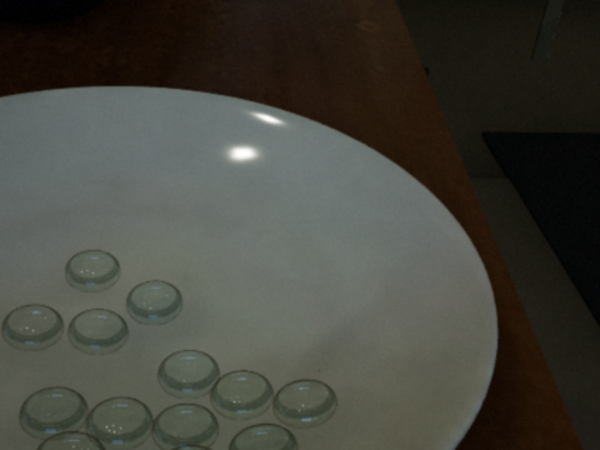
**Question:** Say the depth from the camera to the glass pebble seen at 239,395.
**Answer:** around 0.227m

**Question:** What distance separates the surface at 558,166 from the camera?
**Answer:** around 1.961m

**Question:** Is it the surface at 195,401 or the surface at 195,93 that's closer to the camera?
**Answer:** the surface at 195,401

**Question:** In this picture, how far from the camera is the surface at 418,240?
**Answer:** around 0.282m

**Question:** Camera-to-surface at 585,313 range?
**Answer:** around 1.556m

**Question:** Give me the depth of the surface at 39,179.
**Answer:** around 0.306m

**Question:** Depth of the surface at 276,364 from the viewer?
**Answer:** around 0.249m

